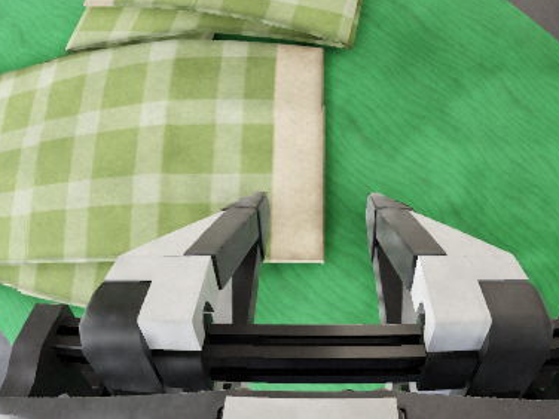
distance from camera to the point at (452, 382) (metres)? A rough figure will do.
0.08 meters
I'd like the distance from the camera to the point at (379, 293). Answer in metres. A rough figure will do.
0.13 meters
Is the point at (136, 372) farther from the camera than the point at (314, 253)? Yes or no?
no
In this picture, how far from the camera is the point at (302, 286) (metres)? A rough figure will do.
0.19 meters
